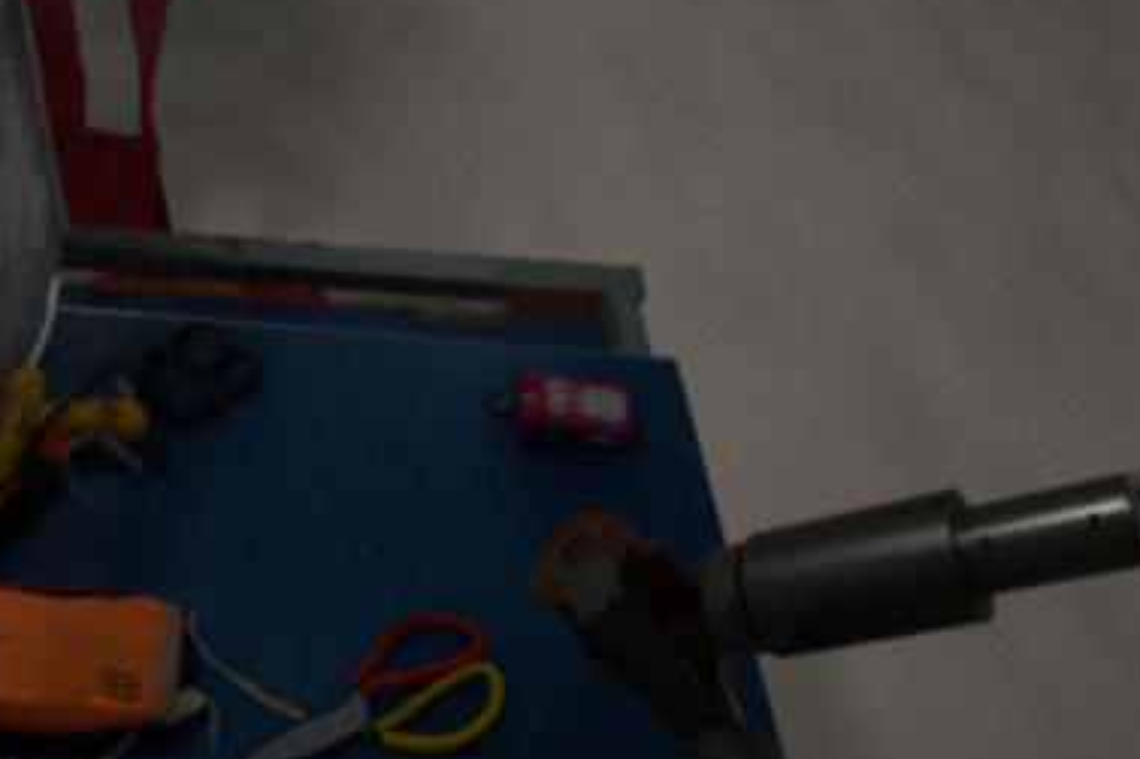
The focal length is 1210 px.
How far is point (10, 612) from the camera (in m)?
0.837
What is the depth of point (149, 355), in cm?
103.3
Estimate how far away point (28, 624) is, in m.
0.834
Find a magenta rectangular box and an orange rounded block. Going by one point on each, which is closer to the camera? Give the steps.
Magenta rectangular box: at (573, 412), depth ≈ 109.7 cm
Orange rounded block: at (25, 669), depth ≈ 81.2 cm
Compare the depths: 81.2 < 109.7
Closer to the camera: orange rounded block
